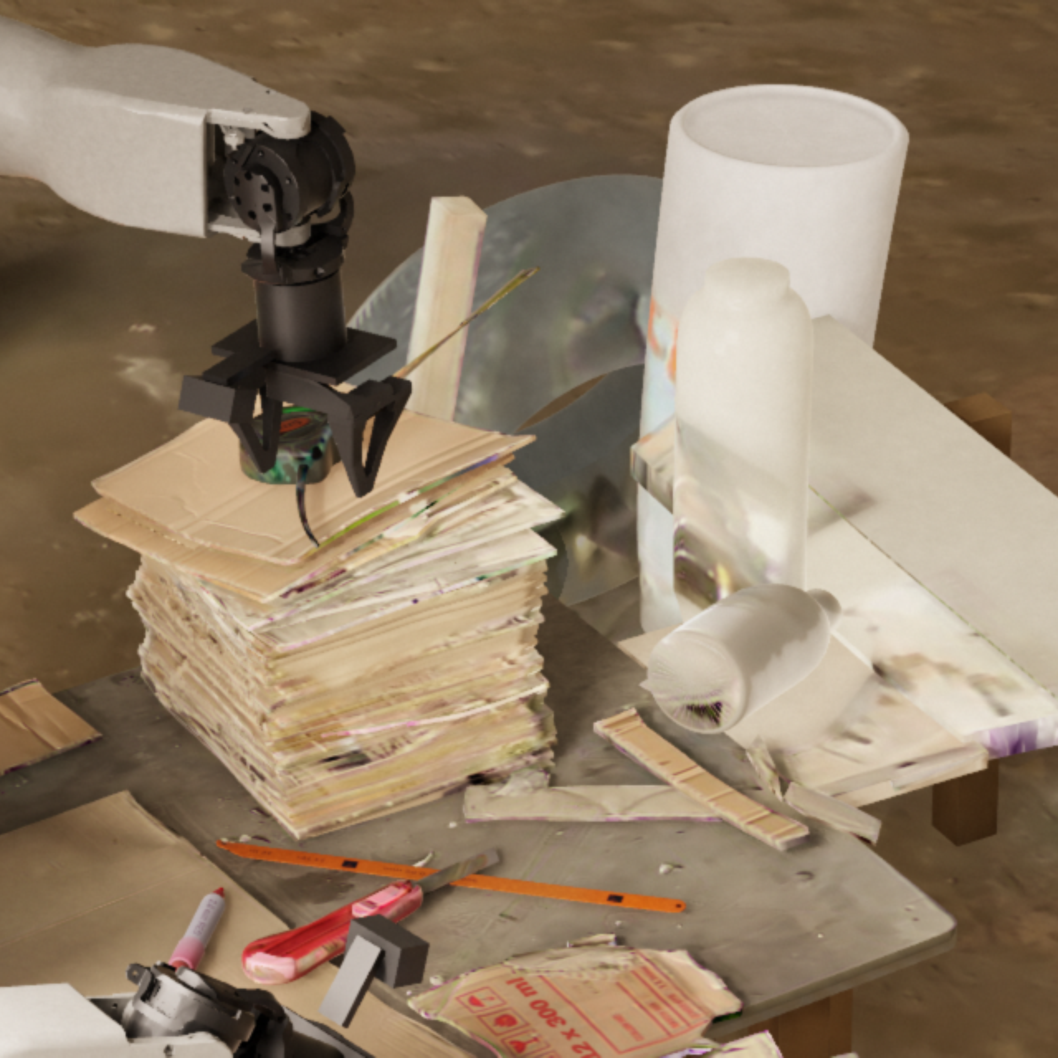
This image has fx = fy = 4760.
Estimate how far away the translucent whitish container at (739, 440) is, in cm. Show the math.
True size ≈ 9.5 cm
Opposite edges: (674, 439), (809, 443)
Apparent size = √((809 − 674)² + (443 − 439)²) = 135 px
Distance = focal length × true size / apparent size = 4760 × 9.5 / 135 = 335.0 cm
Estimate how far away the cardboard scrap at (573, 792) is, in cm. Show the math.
True size ≈ 14.8 cm
Opposite edges: (464, 793), (682, 792)
Apparent size = √((682 − 464)² + (793 − 792)²) = 218 px
Distance = focal length × true size / apparent size = 4760 × 14.8 / 218 = 323.2 cm
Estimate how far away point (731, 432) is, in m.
3.335
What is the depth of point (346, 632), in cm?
317.8
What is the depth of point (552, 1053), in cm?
297.2
